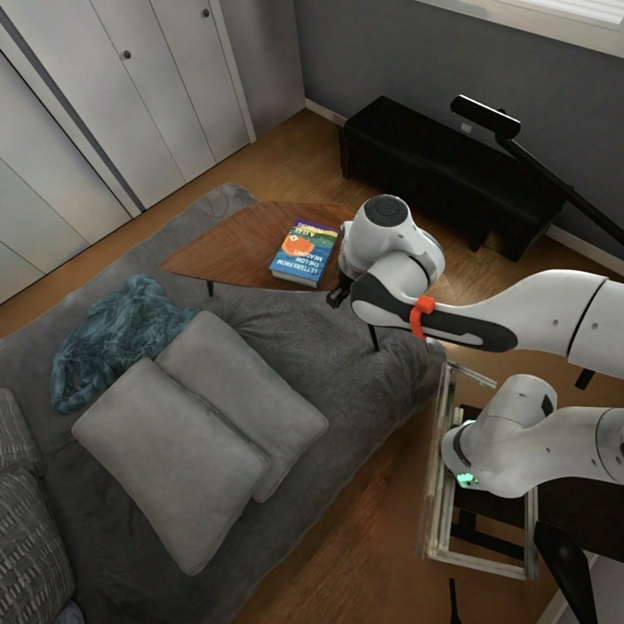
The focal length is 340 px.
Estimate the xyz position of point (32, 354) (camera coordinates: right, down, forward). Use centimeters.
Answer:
(-132.8, 20.4, 162.2)

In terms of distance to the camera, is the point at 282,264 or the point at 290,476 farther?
the point at 290,476

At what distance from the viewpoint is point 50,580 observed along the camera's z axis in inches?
40.69

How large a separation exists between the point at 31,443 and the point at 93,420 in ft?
1.33

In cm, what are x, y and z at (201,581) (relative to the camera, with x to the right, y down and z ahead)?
(-36.7, 89.5, 113.3)

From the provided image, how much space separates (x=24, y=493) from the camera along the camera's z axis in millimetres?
1166

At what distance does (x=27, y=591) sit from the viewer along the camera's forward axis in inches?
37.57

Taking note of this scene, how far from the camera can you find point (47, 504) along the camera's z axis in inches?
48.30

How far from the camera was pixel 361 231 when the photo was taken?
56.2 centimetres

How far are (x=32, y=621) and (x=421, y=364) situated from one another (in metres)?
1.45

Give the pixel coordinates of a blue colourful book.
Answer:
(308, 260)

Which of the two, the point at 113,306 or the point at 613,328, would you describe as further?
the point at 113,306

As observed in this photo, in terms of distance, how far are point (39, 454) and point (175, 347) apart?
69.5 centimetres

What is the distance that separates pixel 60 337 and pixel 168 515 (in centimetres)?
113.9

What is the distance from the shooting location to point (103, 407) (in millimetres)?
1240

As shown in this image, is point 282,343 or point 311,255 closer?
point 311,255

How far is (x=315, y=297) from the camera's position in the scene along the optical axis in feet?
5.32

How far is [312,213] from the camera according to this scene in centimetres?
125.2
